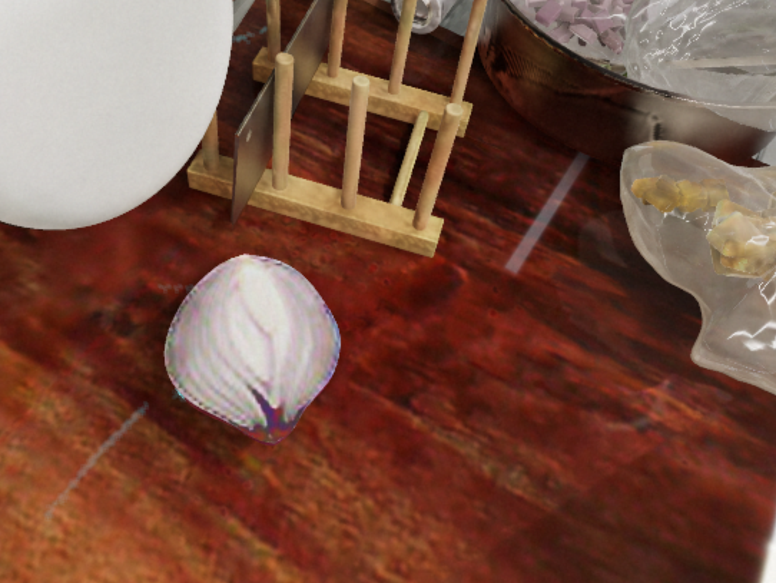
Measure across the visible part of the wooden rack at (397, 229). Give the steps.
Real span ≈ 15.6 cm
Edges: (252, 69), (468, 123)
Apparent span = √((468 - 252)² + (123 - 69)²) = 223 px
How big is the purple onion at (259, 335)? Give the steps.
Real span ≈ 8.4 cm
Edges: (202, 412), (304, 276)
Apparent span = √((304 - 202)² + (412 - 276)²) = 170 px
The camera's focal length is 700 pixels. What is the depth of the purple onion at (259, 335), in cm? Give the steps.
Depth = focal length × real span / apparent span = 700 × 8.4 / 170 = 34.6 cm
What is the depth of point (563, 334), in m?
0.404
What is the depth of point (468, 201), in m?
0.458
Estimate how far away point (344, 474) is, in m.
0.338
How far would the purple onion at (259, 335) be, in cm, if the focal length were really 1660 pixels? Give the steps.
Depth = focal length × real span / apparent span = 1660 × 8.4 / 170 = 82.0 cm
